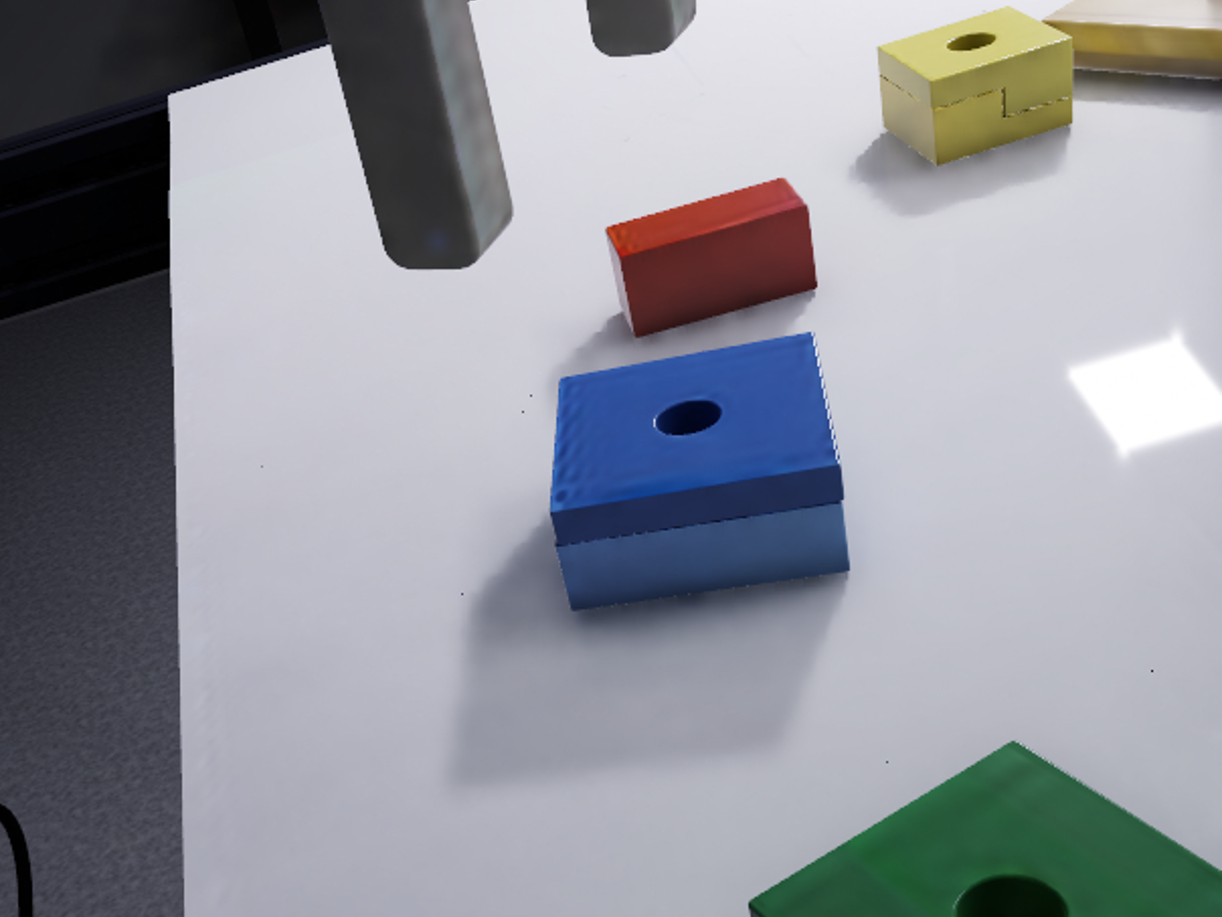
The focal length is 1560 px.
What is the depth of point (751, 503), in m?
0.37
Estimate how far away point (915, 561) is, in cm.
37.5
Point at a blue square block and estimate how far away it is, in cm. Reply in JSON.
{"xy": [739, 415], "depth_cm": 38.9}
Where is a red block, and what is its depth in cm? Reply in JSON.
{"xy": [654, 280], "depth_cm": 49.2}
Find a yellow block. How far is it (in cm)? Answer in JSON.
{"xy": [929, 63], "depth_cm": 54.4}
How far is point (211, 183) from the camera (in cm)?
74.4
